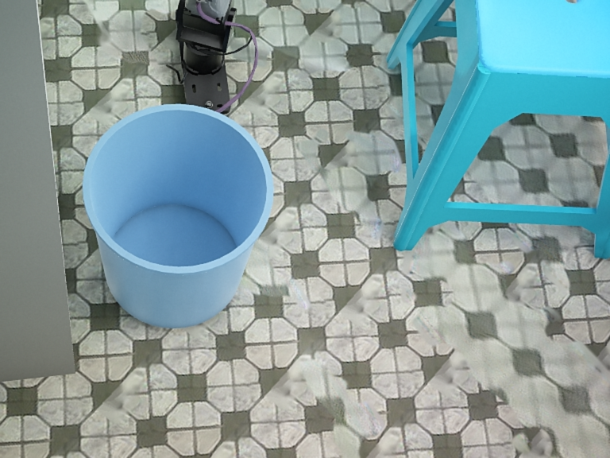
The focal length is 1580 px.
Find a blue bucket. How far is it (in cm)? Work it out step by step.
Pixel: (155, 177)
Edges: (153, 106), (215, 315)
Span in the image = √((215 − 153)² + (315 − 106)²) = 218 px
Physical span ≈ 33.1 cm
Depth = focal length × physical span / span in the image = 1580 × 33.1 / 218 = 239.9 cm
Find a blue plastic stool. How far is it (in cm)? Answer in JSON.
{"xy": [534, 59], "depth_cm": 209.1}
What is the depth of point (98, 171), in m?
2.226
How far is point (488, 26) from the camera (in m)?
2.105
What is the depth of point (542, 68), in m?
2.087
